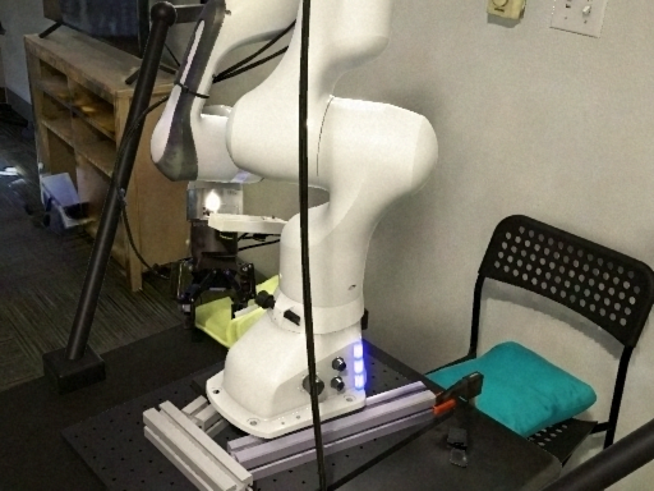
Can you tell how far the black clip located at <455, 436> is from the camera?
~101.8 cm
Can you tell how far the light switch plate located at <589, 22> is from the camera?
~146.0 cm
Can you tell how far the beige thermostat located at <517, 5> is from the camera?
~155.1 cm
